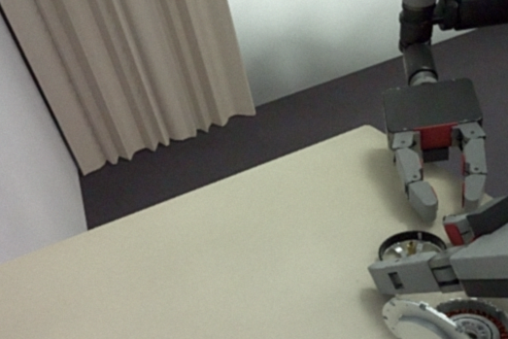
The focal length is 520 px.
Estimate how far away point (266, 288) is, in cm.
70.3
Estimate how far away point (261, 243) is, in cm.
78.8
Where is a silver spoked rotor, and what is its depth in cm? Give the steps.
Location: (397, 240)
Opposite edges: (379, 248), (440, 238)
Apparent size = sqrt((440 - 379)**2 + (248 - 238)**2) = 62 px
Actual size ~ 8.0 cm
Depth = focal length * actual size / apparent size = 520 * 8.0 / 62 = 67.1 cm
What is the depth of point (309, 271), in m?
0.712
